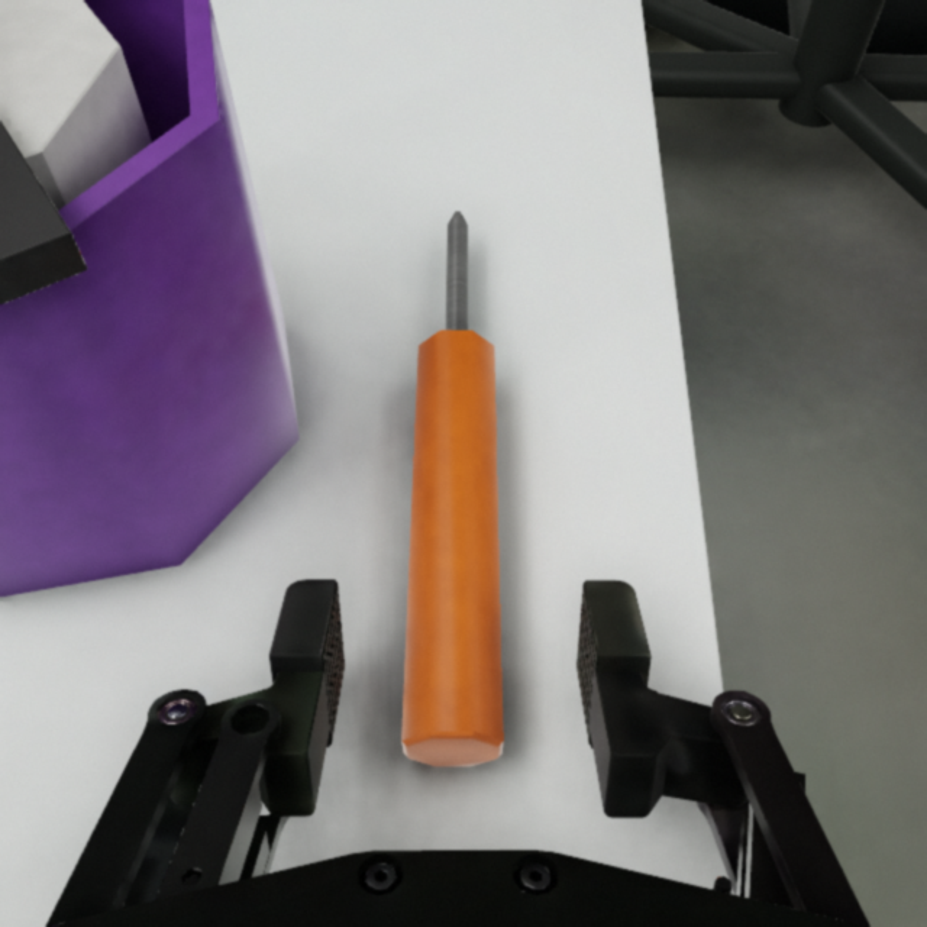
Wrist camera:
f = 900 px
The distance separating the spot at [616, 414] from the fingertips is 2.8 inches.
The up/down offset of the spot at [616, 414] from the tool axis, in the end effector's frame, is 0.4 inches up.
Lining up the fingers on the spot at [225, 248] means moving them 1.4 inches to the left and 2.2 inches up.
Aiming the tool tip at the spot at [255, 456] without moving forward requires 1.6 inches to the left and 0.4 inches up.
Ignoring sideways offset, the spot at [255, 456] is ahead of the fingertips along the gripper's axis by 1.7 inches.
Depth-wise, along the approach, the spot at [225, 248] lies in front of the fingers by 1.0 inches.
